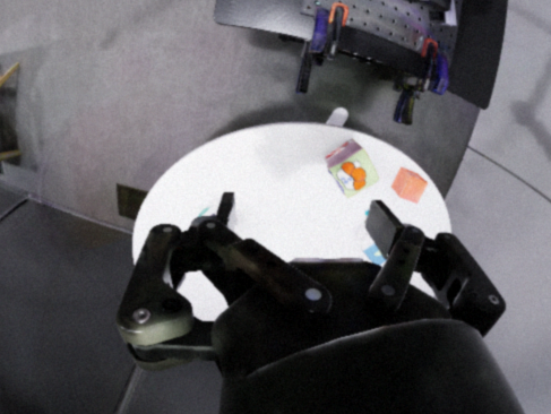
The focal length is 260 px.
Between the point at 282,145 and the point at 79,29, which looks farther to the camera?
the point at 79,29

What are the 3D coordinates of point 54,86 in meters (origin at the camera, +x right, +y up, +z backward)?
(-1.381, 0.737, -1.095)

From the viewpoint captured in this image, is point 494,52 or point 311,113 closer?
point 494,52

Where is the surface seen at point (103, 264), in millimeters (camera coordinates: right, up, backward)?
(-1013, -363, -1301)

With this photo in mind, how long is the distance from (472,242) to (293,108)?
3.776 ft

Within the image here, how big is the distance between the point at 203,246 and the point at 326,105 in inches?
47.31

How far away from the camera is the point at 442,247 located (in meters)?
0.11

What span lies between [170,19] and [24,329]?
169.9 centimetres

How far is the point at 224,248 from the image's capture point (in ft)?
0.32

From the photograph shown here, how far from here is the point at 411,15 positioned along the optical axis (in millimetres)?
334

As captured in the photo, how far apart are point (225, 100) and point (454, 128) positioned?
1.24m

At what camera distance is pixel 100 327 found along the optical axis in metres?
0.97

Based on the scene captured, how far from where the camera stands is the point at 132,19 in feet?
3.08

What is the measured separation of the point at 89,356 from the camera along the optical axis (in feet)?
2.70

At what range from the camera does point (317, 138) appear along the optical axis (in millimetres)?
517

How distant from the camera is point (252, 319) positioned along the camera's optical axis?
0.235ft

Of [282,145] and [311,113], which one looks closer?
[282,145]
